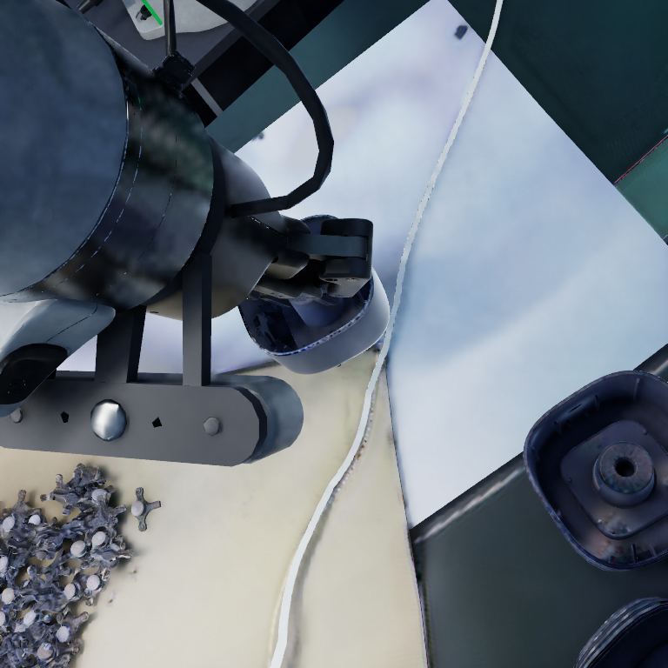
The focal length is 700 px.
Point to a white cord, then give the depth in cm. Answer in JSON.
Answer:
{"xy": [402, 269], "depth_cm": 51.9}

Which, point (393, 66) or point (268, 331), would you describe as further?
point (393, 66)

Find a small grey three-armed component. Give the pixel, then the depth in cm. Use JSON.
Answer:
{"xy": [142, 511], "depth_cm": 52.0}

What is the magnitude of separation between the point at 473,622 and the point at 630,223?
0.928 feet

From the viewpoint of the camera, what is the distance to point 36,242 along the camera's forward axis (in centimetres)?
18.0

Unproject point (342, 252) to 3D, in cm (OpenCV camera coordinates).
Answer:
(0.4, -3.6, 31.1)

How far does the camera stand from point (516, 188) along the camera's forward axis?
0.515 metres

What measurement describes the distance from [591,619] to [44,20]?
415 mm

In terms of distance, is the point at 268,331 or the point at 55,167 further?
the point at 268,331

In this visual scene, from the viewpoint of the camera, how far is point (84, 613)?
0.505 metres

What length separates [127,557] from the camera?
1.701 ft

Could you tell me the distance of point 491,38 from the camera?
0.562 meters

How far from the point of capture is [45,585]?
1.709ft

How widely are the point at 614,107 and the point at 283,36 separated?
382mm

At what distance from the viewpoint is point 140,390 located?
0.802 feet

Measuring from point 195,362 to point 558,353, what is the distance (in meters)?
0.301

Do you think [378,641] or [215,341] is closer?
[378,641]

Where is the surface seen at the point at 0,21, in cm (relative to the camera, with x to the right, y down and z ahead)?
(-7.1, -6.7, 15.0)

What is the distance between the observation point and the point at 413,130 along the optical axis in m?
0.561
